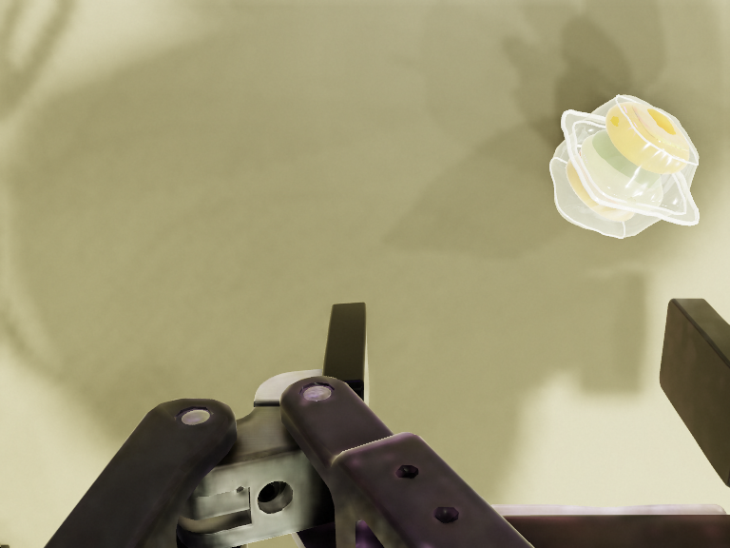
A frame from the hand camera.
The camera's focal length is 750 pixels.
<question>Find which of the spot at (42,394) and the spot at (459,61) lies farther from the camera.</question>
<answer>The spot at (42,394)</answer>
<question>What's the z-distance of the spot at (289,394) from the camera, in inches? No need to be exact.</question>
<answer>5 inches</answer>
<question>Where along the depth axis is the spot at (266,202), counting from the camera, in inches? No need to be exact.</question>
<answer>9 inches</answer>
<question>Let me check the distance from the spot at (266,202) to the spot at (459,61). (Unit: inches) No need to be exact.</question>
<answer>3 inches</answer>
